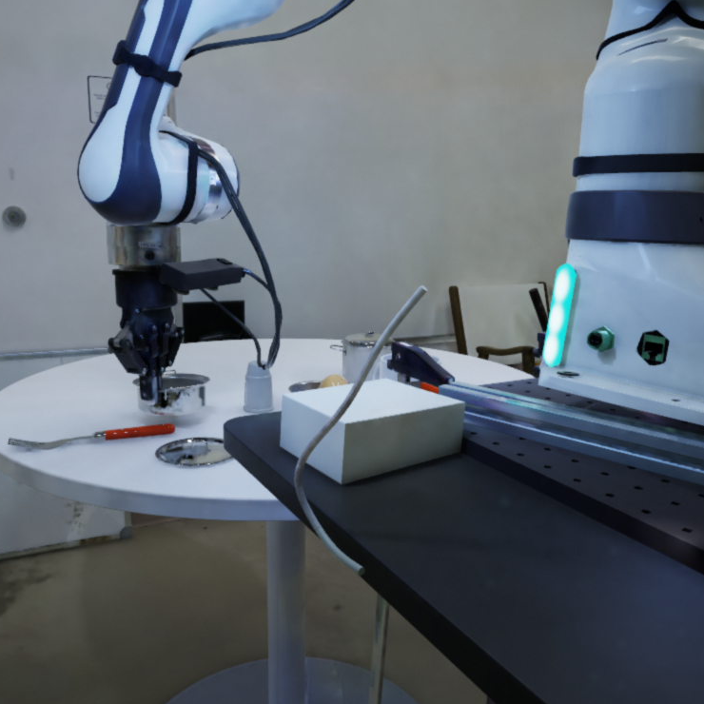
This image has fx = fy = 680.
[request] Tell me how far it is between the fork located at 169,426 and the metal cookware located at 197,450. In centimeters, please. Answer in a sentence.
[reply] The 3D distance between the fork located at 169,426 and the metal cookware located at 197,450 comes to 8.3 cm.
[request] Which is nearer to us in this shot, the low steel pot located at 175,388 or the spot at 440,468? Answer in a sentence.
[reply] Checking the low steel pot located at 175,388 against the spot at 440,468, the one with less depth is the spot at 440,468.
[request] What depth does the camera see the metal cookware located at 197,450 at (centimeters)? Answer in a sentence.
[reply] Relative to the camera, the metal cookware located at 197,450 sits at a depth of 82.2 cm.
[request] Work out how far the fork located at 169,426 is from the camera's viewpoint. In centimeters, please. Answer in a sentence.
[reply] As far as I can tell, the fork located at 169,426 is 88.5 cm from the camera.
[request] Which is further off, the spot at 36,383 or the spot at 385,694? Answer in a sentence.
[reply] Measured from the camera, the farther of the spot at 36,383 and the spot at 385,694 is the spot at 385,694.
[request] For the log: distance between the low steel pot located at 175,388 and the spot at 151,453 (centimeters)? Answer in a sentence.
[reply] The 3D distance between the low steel pot located at 175,388 and the spot at 151,453 comes to 9.1 cm.
